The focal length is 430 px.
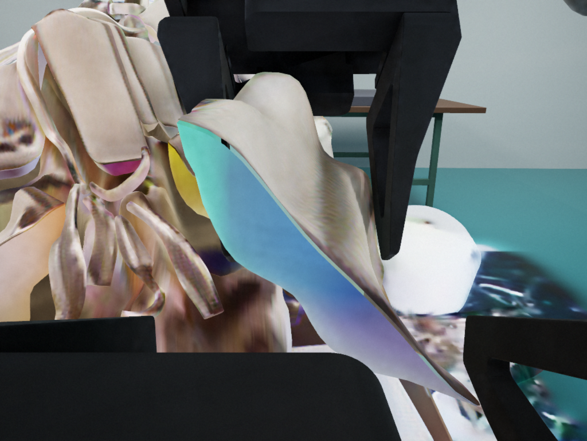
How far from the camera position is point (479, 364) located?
0.11 meters

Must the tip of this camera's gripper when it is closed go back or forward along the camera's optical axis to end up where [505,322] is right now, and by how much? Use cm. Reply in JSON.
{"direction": "back", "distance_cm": 2.4}

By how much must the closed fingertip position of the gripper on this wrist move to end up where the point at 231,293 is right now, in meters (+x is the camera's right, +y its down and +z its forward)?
(-0.049, 0.019, 0.187)

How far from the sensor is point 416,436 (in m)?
0.31

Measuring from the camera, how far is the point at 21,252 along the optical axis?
0.25 meters

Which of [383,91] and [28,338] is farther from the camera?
[383,91]

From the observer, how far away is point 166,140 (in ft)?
1.36

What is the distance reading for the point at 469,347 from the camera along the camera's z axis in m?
0.12

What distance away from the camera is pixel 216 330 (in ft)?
1.02

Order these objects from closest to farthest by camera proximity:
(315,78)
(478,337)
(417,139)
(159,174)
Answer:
1. (478,337)
2. (417,139)
3. (315,78)
4. (159,174)

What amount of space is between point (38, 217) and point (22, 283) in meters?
0.04

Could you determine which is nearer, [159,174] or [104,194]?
[104,194]

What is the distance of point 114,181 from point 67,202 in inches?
1.31

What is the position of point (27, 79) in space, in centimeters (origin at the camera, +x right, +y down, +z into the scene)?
(-18.2, -9.6, 29.5)

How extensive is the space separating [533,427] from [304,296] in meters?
0.06

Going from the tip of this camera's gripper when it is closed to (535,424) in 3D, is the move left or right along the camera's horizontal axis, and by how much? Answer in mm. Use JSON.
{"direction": "right", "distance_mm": 49}

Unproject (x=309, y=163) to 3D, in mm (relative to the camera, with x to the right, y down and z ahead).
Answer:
(5, -18, 142)

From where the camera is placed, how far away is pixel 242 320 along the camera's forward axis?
309 millimetres

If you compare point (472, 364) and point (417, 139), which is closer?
point (472, 364)

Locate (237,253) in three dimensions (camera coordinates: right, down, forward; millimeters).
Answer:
(-15, 9, 115)

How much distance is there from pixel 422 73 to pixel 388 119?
0.127 feet

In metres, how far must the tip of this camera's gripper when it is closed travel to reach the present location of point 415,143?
0.07

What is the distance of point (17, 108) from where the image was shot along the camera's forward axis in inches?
12.36

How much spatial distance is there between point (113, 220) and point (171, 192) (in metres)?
0.06

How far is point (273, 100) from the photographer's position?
0.16m

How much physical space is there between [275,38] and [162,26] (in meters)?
0.04

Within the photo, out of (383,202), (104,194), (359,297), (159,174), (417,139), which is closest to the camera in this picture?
(359,297)
